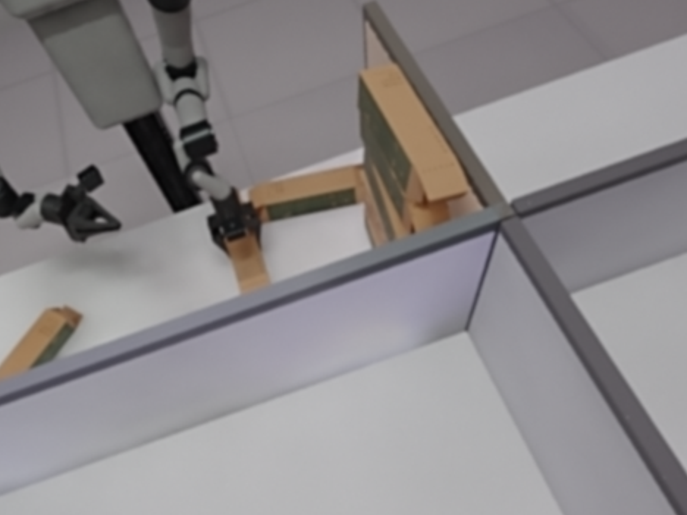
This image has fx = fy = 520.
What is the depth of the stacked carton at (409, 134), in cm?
78.4
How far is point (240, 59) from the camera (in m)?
2.590
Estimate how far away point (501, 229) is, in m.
0.705
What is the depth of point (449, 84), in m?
2.302
